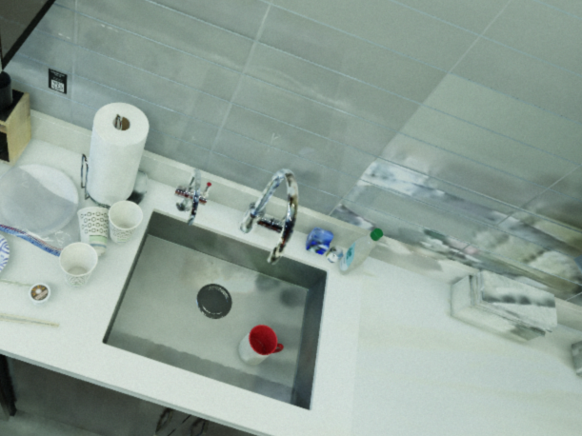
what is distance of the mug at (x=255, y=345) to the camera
Roughly 1.63 m from the viewpoint.
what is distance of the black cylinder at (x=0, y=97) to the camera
Roughly 1.25 m from the viewpoint.
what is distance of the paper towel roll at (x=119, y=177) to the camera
Roughly 1.34 m from the viewpoint.
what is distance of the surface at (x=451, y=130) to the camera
Roughly 1.27 m from the viewpoint.
